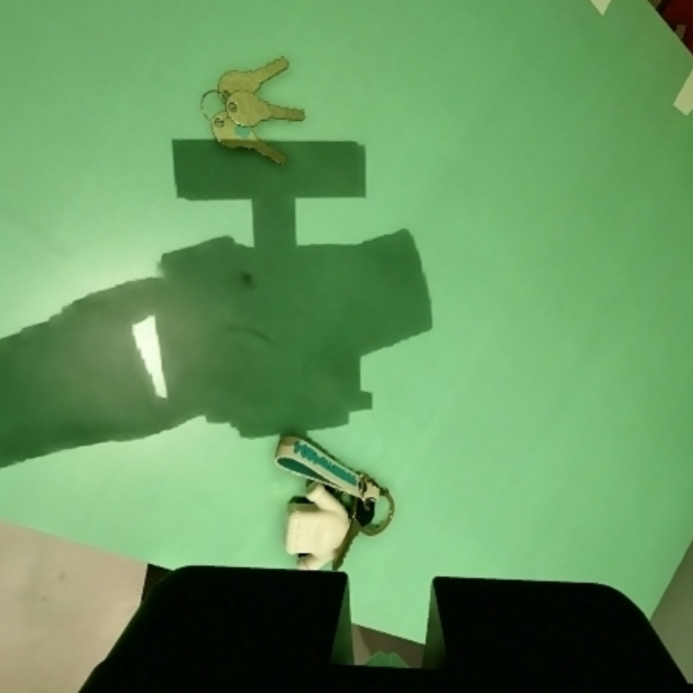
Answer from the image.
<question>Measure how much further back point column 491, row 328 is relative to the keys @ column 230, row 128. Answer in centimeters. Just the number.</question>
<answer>7.1</answer>
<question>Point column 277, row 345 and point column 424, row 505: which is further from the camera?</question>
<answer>point column 424, row 505</answer>
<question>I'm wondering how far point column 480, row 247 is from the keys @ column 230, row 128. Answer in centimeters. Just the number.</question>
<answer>17.4</answer>
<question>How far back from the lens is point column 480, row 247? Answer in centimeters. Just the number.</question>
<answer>32.0</answer>
